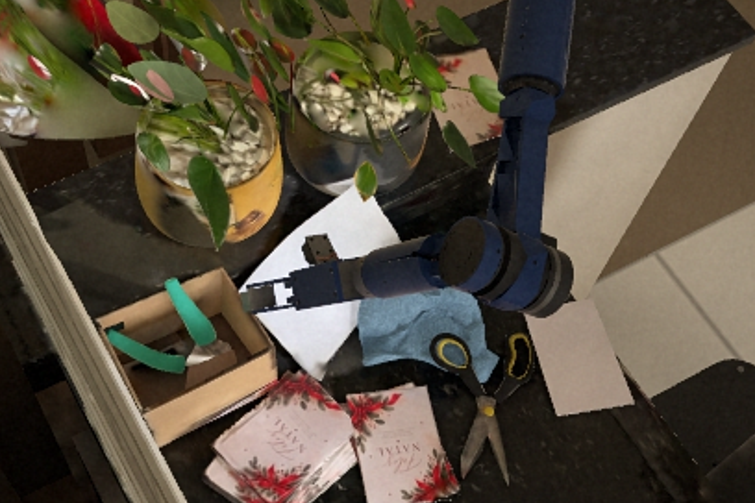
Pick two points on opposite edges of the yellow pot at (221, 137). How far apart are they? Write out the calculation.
Physical span: about 17.6 cm
Edges: (135, 135), (292, 77)
Span in pixels = sqrt((292 - 135)^2 + (135 - 77)^2) = 167 px
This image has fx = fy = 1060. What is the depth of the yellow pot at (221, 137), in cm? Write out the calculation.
Depth = focal length * physical span / span in pixels = 1060 * 17.6 / 167 = 111.7 cm
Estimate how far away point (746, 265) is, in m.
2.464
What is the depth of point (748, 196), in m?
2.551
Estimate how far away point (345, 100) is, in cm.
123.3
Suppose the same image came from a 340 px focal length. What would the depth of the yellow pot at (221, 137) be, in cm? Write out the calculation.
Depth = focal length * physical span / span in pixels = 340 * 17.6 / 167 = 35.8 cm
